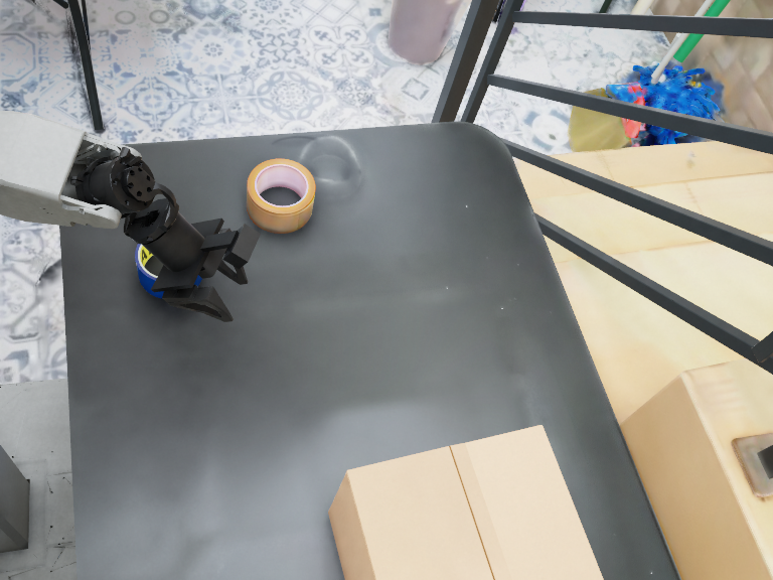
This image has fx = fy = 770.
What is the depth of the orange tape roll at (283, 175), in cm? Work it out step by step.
True size ≈ 11.3 cm
Edge pixels: (281, 159), (281, 233)
Size in the image = 233 - 159 = 74 px
Depth = focal length · true size / size in the image = 770 · 11.3 / 74 = 117.6 cm
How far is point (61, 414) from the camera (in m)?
1.441
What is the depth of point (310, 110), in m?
2.251
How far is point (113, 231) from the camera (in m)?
1.116
